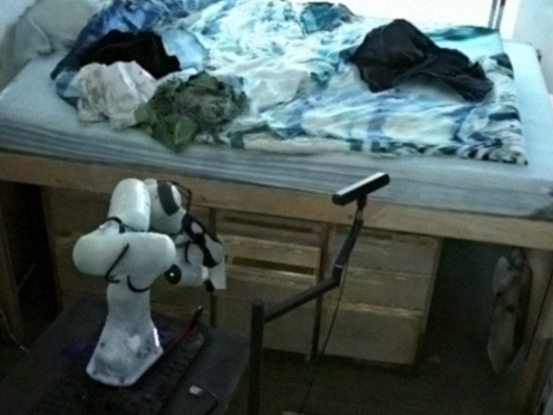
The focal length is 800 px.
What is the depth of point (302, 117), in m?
2.763
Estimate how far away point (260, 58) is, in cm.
310.7
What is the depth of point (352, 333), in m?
3.214
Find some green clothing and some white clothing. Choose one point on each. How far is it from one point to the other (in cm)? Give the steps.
Green clothing: at (196, 104), depth ≈ 260.6 cm
White clothing: at (116, 94), depth ≈ 262.3 cm
Gap across the image ≈ 26.9 cm
Depth gap = 262.3 - 260.6 = 1.7 cm
Total distance = √(gap across the image² + depth gap²) = √(26.9² + 1.7²) = 27.0 cm
